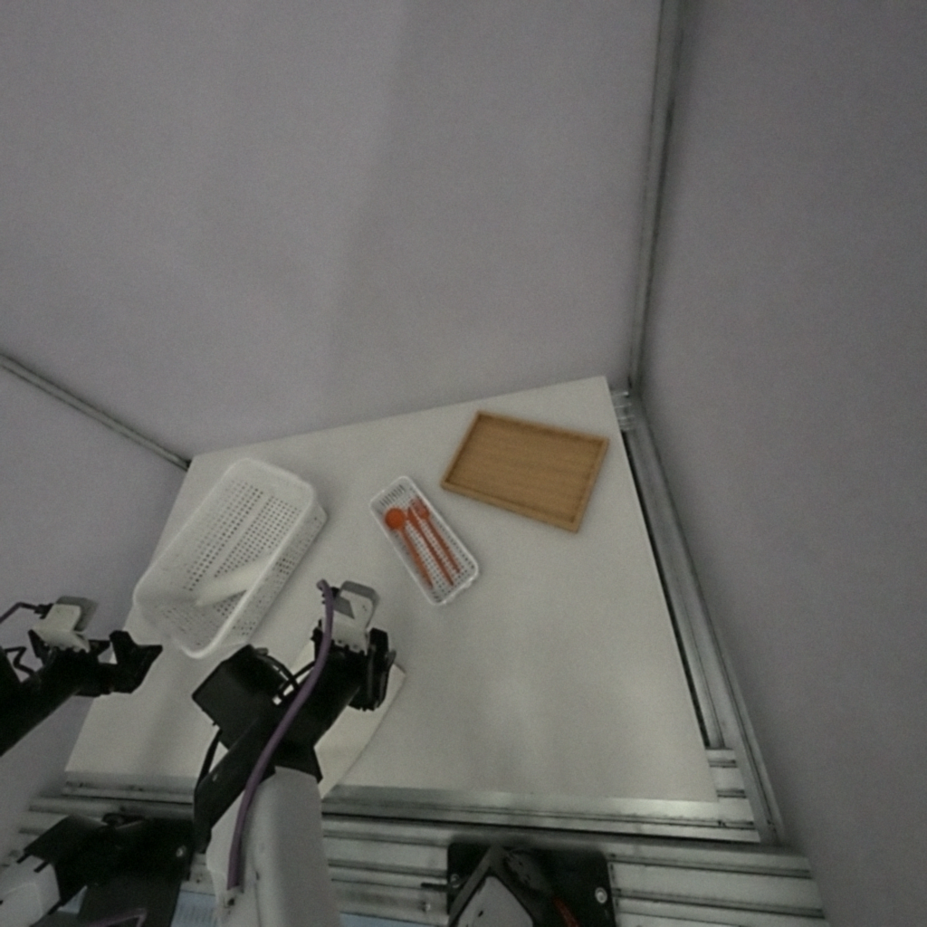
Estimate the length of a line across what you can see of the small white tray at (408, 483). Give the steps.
Actual size ≈ 10.5 cm
Edges: (399, 558), (445, 522)
Size in the image = √((445 - 399)² + (558 - 522)²) = 58 px
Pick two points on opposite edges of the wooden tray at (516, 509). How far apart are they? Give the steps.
Actual size ≈ 27.6 cm
Edges: (441, 484), (578, 530)
Size in the image = √((578 - 441)² + (530 - 484)²) = 145 px
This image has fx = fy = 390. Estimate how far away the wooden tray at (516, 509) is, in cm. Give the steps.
Depth = focal length × actual size / size in the image = 390 × 27.6 / 145 = 74.2 cm
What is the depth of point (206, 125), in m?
0.47
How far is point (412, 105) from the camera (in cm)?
45.8
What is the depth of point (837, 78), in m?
0.24
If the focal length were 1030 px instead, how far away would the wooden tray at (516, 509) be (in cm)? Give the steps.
Depth = focal length × actual size / size in the image = 1030 × 27.6 / 145 = 196.1 cm
